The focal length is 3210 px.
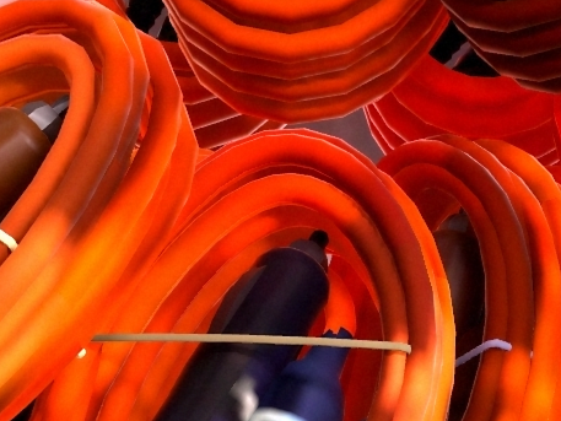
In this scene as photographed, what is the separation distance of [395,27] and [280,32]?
3.1 cm

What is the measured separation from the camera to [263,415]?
0.745m

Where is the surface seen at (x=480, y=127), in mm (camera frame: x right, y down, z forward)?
(52, -22, 839)

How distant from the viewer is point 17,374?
709mm

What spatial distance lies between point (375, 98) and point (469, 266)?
0.057 metres

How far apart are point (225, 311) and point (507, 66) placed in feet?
0.316

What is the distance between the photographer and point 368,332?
82.2 centimetres

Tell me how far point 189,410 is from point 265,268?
4.5 cm

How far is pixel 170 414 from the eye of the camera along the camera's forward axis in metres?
0.737

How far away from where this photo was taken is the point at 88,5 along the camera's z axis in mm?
745

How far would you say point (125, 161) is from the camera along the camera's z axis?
727mm

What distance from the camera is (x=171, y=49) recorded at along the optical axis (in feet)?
2.787

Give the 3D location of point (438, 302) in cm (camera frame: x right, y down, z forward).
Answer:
(3.7, 2.2, 75.6)

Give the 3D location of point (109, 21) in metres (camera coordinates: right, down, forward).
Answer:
(-0.039, -0.043, 0.739)

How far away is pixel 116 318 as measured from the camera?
2.498 feet

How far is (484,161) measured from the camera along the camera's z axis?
31.52 inches
